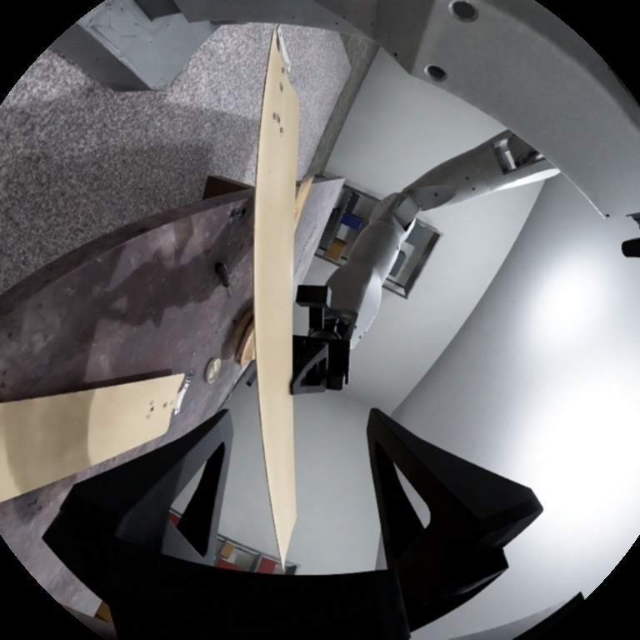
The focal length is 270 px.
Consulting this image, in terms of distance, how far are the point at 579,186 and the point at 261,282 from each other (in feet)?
1.637

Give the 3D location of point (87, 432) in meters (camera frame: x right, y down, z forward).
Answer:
(-0.275, 0.134, 0.209)

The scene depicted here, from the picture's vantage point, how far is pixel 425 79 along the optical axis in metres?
0.245

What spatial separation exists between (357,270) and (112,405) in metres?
0.474

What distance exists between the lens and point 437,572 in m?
0.039

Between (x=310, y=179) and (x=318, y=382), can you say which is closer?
(x=318, y=382)

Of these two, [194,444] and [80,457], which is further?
[80,457]

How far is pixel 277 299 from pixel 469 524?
219 millimetres

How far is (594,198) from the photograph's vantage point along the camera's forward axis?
23.2 cm

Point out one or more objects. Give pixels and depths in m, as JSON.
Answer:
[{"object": "beige fan blade", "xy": [268, 164], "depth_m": 0.180}]

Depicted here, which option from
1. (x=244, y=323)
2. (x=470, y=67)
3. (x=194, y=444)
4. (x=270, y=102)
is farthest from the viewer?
(x=244, y=323)

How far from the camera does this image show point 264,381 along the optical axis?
199 mm

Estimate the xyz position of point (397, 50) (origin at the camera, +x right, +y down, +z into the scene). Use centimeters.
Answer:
(11.0, -38.1, 22.4)

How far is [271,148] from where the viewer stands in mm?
181

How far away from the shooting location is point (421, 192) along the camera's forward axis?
60.0 centimetres

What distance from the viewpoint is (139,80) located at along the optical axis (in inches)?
13.30

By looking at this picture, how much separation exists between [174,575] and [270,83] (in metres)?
0.263

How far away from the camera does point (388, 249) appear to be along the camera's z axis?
556 mm
